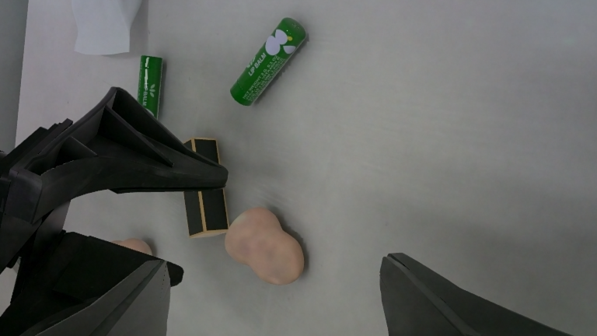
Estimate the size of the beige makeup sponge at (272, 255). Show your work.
Real size ≈ 5.6 cm
Opposite edges: (235, 218), (296, 279)
Apparent size = √((296 - 235)² + (279 - 218)²) = 86 px
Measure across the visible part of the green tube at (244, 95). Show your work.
Real size ≈ 1.9 cm
Opposite edges: (231, 86), (253, 102)
Apparent size = √((253 - 231)² + (102 - 86)²) = 27 px
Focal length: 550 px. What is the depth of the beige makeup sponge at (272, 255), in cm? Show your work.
Distance = focal length × real size / apparent size = 550 × 5.6 / 86 = 35.8 cm
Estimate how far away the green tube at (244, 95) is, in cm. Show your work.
Distance = focal length × real size / apparent size = 550 × 1.9 / 27 = 38.7 cm
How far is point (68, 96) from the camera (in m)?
0.66
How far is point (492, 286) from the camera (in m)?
0.27
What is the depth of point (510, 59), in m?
0.26
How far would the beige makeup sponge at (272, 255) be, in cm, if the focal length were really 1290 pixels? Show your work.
Distance = focal length × real size / apparent size = 1290 × 5.6 / 86 = 84.0 cm
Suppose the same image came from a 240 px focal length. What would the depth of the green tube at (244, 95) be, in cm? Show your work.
Distance = focal length × real size / apparent size = 240 × 1.9 / 27 = 16.9 cm
